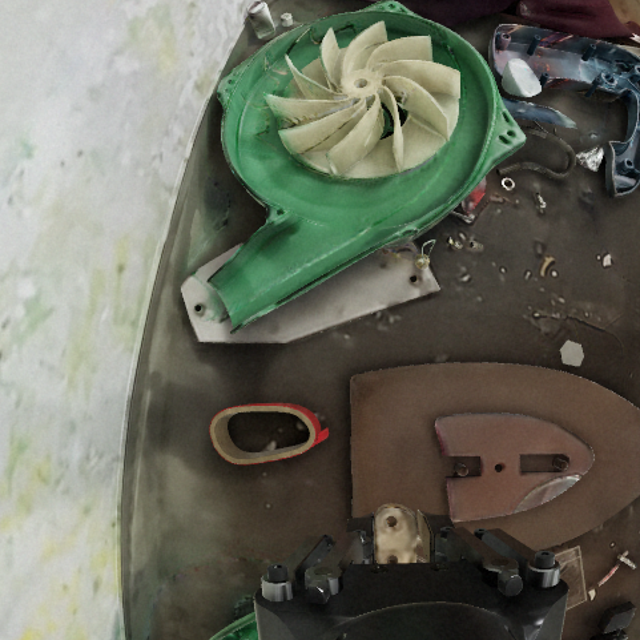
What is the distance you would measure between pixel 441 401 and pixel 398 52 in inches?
9.85

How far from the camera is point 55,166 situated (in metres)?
0.17

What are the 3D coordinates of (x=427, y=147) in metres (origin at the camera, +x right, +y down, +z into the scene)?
(0.068, -0.117, 0.268)

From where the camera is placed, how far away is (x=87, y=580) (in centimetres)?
19.7

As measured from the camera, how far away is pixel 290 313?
0.971 feet

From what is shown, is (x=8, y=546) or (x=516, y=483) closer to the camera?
(x=8, y=546)

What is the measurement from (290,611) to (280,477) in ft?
0.64

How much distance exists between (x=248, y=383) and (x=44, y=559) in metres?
0.18

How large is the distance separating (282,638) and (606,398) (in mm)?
272

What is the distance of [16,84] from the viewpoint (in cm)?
12.9

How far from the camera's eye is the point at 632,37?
284 mm

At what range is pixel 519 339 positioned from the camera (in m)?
0.28

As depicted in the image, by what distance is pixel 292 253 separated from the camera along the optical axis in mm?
282

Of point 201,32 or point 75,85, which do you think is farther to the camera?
point 201,32

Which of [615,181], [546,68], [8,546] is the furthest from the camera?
[546,68]

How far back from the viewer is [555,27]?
27.7 cm

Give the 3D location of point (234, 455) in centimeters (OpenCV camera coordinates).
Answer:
(-5.7, 8.7, 26.9)
